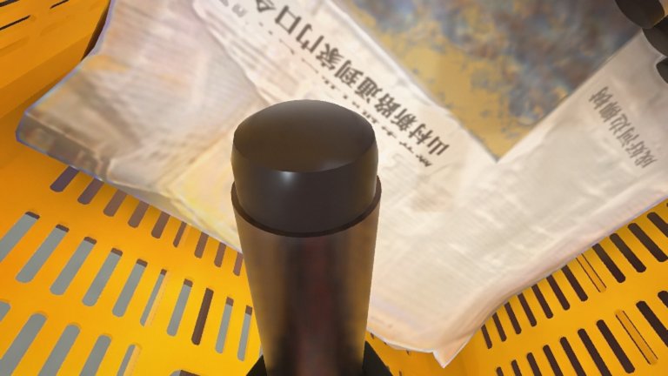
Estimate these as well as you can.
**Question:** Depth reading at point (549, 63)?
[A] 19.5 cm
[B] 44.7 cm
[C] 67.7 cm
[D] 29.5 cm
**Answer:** [A] 19.5 cm

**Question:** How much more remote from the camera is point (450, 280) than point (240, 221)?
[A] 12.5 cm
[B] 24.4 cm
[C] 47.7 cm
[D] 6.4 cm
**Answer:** [B] 24.4 cm

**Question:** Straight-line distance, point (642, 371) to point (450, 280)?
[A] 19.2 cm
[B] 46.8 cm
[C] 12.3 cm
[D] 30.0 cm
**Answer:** [C] 12.3 cm

